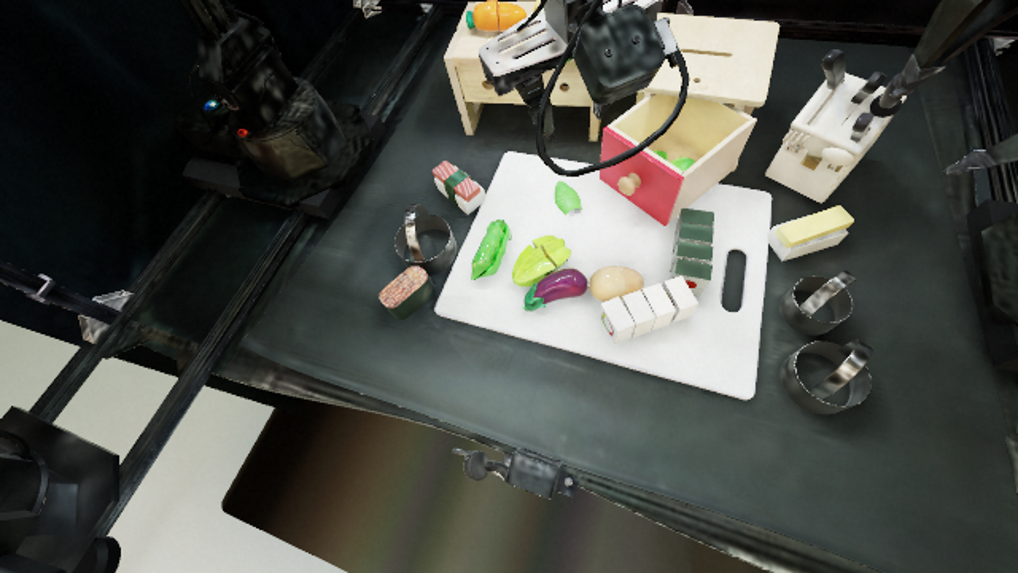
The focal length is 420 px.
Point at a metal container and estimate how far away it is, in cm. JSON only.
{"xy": [851, 368], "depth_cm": 35.6}
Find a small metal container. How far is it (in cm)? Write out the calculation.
Position in the image: (813, 303)
Opposite edges: (815, 275), (823, 332)
Apparent size = √((823 - 815)² + (332 - 275)²) = 58 px
Physical size ≈ 6.2 cm
Depth = focal length × physical size / apparent size = 420 × 6.2 / 58 = 44.9 cm
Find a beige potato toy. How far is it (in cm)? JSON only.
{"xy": [600, 284], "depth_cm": 45.5}
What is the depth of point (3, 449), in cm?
47.8
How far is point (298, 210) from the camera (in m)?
0.61
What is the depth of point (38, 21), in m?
0.48
